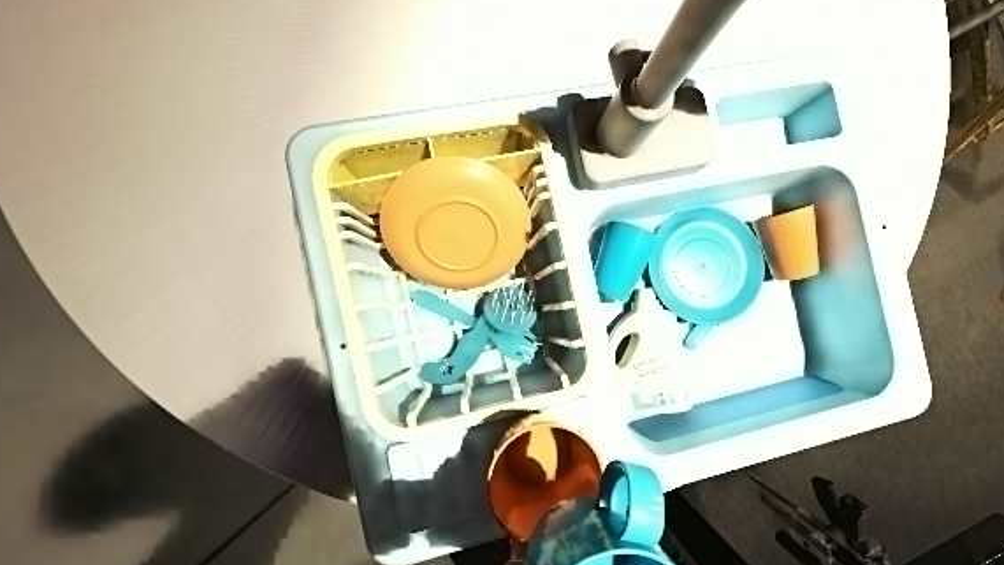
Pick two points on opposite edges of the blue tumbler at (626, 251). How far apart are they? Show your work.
True size ≈ 5.5 cm
Edges: (611, 298), (635, 225)
Size in the image = √((635 - 611)² + (298 - 225)²) = 77 px
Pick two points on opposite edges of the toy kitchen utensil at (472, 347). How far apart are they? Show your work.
True size ≈ 9.7 cm
Edges: (437, 383), (530, 290)
Size in the image = √((530 - 437)² + (383 - 290)²) = 132 px
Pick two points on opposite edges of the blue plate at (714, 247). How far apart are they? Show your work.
True size ≈ 10.0 cm
Edges: (663, 222), (748, 308)
Size in the image = √((748 - 663)² + (308 - 222)²) = 121 px
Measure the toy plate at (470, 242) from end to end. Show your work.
True size ≈ 9.6 cm
Edges: (380, 221), (531, 221)
Size in the image = 531 - 380 = 151 px
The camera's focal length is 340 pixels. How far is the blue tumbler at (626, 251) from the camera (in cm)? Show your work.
Depth = focal length · true size / size in the image = 340 · 5.5 / 77 = 24.3 cm
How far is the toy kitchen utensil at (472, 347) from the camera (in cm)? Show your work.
Depth = focal length · true size / size in the image = 340 · 9.7 / 132 = 25.0 cm
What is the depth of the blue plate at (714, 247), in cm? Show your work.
Depth = focal length · true size / size in the image = 340 · 10.0 / 121 = 28.1 cm
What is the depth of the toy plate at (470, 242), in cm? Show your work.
Depth = focal length · true size / size in the image = 340 · 9.6 / 151 = 21.6 cm
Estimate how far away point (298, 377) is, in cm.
28.9
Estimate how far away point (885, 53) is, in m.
0.359
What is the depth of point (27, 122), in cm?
27.0
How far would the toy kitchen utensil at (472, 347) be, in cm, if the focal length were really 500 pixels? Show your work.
Depth = focal length · true size / size in the image = 500 · 9.7 / 132 = 36.7 cm
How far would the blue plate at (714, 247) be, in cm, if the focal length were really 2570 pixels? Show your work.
Depth = focal length · true size / size in the image = 2570 · 10.0 / 121 = 212.4 cm
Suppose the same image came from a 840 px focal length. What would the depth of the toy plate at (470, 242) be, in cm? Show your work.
Depth = focal length · true size / size in the image = 840 · 9.6 / 151 = 53.4 cm
